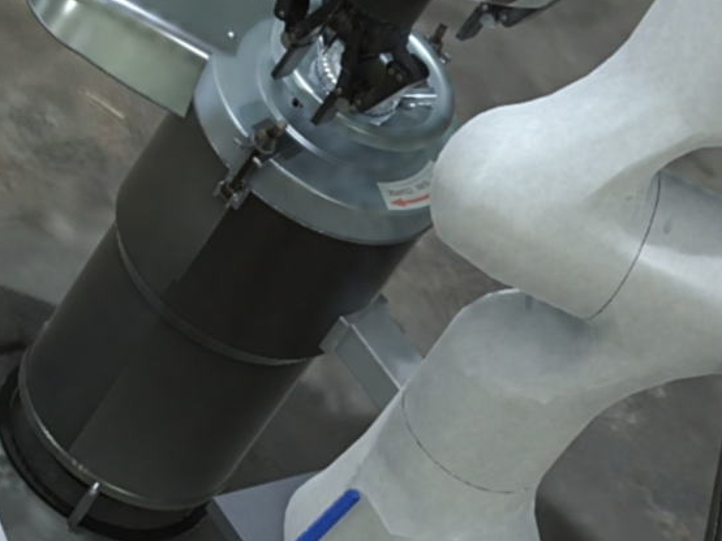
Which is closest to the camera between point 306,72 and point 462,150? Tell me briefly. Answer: Looks like point 462,150.
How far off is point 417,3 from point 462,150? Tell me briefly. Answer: 0.48 metres
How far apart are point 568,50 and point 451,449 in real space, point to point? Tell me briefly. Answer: Around 1.56 metres, point to point.
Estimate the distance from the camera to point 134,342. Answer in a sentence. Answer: It's 4.02 metres away.
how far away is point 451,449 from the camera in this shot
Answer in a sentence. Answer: It's roughly 3.38 metres from the lens.
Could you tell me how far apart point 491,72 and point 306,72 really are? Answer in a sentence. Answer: It comes to 0.87 metres.
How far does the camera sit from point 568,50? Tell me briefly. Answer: 4.90 metres.
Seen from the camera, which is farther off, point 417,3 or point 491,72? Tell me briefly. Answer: point 491,72
